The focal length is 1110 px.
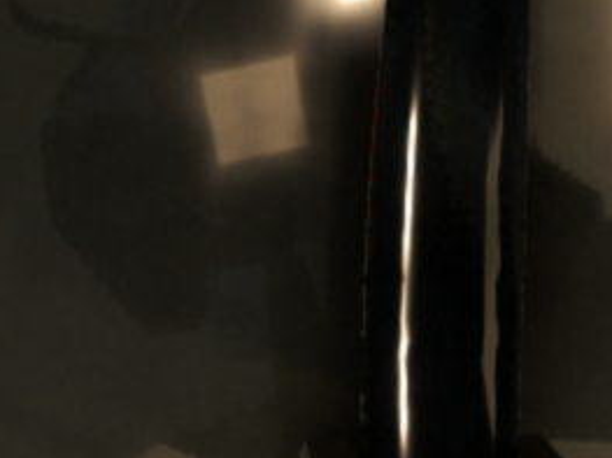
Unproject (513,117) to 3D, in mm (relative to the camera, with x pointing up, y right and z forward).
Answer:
(14, 25, 144)

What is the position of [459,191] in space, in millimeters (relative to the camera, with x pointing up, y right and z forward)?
(5, 19, 145)

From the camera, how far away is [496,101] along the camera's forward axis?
0.467 feet

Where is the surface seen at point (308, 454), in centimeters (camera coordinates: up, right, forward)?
(-3.2, 0.0, 15.8)

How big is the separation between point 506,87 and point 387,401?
0.043 meters

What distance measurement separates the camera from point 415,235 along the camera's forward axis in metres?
0.146

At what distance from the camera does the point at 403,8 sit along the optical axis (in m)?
0.138

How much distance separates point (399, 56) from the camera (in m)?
0.139

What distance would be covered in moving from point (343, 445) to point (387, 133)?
47 millimetres

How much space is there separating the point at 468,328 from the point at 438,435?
15 millimetres

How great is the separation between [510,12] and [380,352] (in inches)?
1.80

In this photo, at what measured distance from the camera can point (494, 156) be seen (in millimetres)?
144

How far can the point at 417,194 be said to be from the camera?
0.144 meters

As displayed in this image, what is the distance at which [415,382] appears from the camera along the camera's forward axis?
150 mm

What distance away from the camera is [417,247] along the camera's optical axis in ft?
0.480

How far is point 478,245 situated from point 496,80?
0.021 meters

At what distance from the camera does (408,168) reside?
14.3 cm
